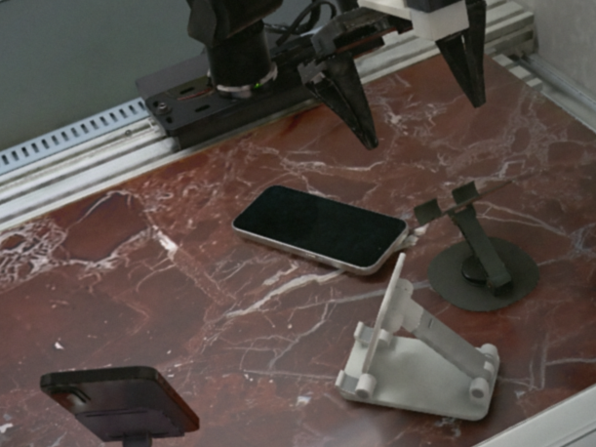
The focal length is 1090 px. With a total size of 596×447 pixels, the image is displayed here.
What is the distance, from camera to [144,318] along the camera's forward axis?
89.7cm

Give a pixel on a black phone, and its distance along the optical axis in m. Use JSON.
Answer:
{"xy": [153, 386], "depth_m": 0.644}

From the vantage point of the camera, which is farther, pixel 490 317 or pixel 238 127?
pixel 238 127

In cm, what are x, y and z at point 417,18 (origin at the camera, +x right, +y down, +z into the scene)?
(8.3, -14.2, 75.9)

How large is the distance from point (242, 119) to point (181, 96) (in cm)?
6.7

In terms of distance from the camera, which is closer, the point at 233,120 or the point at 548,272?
the point at 548,272

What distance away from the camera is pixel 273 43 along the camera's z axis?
1.17 meters

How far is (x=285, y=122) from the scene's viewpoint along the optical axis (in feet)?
3.57

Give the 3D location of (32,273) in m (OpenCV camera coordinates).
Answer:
(-0.237, 0.045, 0.961)

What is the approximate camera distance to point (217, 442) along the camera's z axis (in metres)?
0.79

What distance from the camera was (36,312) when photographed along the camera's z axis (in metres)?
0.92

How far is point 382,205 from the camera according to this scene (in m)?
0.97

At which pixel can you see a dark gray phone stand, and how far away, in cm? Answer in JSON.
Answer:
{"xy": [494, 277], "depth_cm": 85.6}

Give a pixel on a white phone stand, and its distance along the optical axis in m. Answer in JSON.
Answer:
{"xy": [437, 363], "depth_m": 0.807}

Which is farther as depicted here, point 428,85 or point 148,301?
point 428,85

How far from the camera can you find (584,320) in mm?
830

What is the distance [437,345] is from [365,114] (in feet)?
0.60

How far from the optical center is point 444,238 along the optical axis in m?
0.92

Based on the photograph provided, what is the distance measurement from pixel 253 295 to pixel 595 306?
27.1cm

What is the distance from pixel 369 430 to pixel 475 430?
7.4cm
